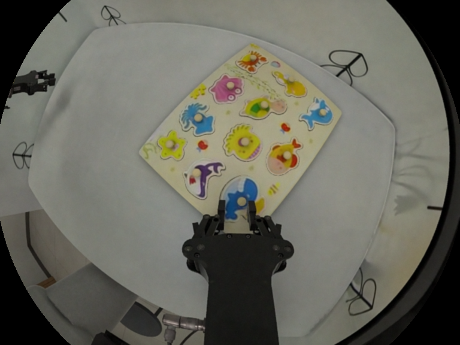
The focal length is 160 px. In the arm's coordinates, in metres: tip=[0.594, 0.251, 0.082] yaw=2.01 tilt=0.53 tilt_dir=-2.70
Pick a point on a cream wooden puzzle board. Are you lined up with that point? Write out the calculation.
Cream wooden puzzle board: pixel (272, 190)
Going straight down, the gripper lands at: (234, 200)
Offset right in the image ≈ 0.057 m
Offset up in the image ≈ 0.017 m
Image right, in the arm's axes = (cos(yaw), sin(yaw)) = (cos(2.01), sin(2.01)) = (-0.425, 0.905)
Image up, in the arm's axes = (-sin(yaw), cos(yaw)) = (-0.905, -0.425)
Move = offset right · image right + offset up · image up = 0.057 · (-0.425, 0.905) + 0.017 · (-0.905, -0.425) = (-0.040, 0.044) m
New position = tip + move = (0.594, 0.251) + (-0.040, 0.044) = (0.554, 0.295) m
Distance to move = √((-0.040)² + 0.044²) = 0.059 m
Lined up (within 0.02 m)? 0.059 ≥ 0.02, so no
